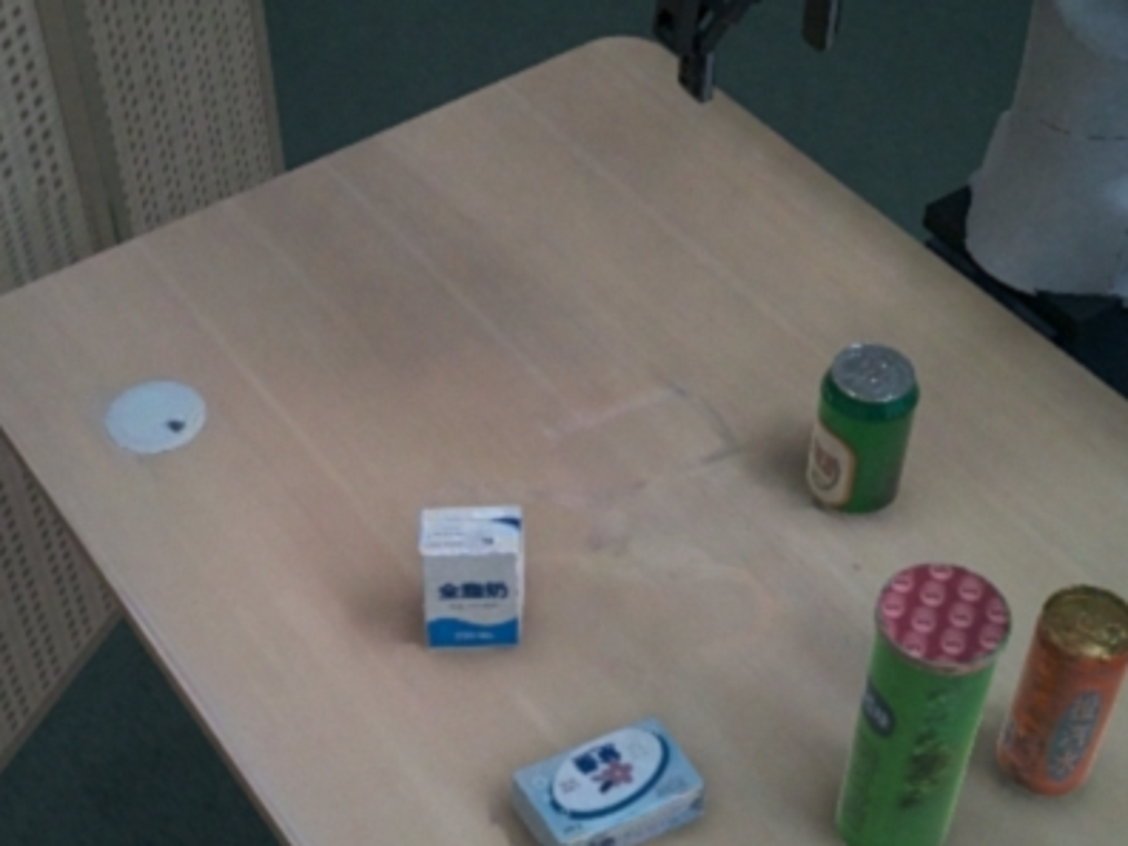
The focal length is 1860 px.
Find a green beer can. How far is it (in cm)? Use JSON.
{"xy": [878, 442], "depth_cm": 125.5}
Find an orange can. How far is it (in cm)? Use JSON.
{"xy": [1083, 619], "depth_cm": 106.8}
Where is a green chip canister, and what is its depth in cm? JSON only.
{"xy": [895, 730], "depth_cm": 103.1}
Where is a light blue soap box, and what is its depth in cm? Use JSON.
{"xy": [642, 790], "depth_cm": 113.5}
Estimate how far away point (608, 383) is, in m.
1.42
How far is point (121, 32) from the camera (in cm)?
186.1
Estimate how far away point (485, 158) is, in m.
1.61
